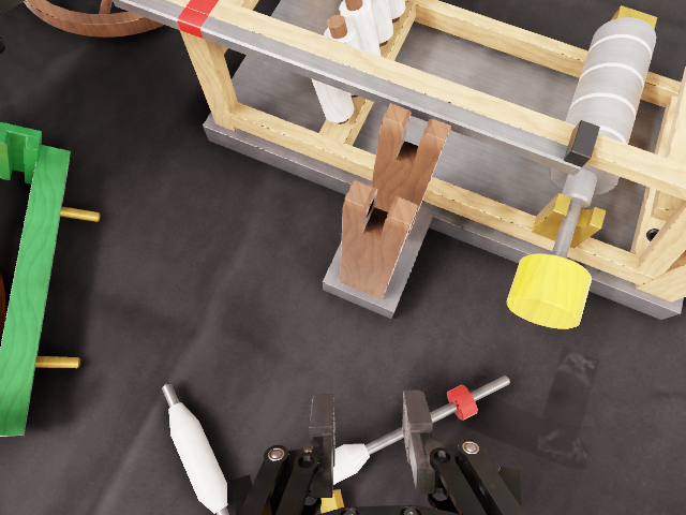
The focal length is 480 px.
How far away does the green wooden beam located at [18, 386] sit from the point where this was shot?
Roughly 21.1 cm
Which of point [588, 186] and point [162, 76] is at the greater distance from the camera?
Point [162, 76]
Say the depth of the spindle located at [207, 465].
Roughly 20.8 cm
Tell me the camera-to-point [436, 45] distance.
Roughly 28.1 cm
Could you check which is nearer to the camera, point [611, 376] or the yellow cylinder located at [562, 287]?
The yellow cylinder located at [562, 287]
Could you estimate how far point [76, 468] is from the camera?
Roughly 21.9 cm
